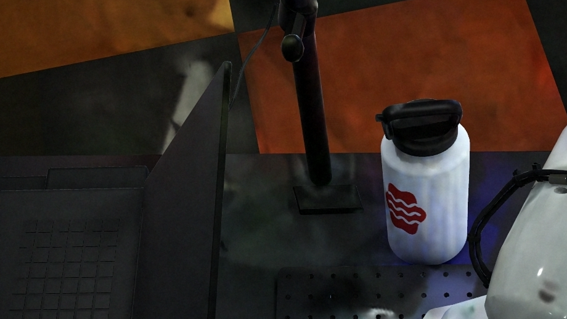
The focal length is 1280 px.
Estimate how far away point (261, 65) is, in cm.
266.8
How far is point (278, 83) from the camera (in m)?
2.639
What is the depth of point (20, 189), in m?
1.459
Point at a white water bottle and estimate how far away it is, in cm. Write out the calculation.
Location: (410, 215)
Edge pixels: (384, 199), (468, 192)
Span in pixels = sqrt((468 - 384)^2 + (199 - 192)^2) = 84 px
Real span: about 9.0 cm
Distance from the camera = focal length * real span / span in pixels = 1280 * 9.0 / 84 = 137.1 cm
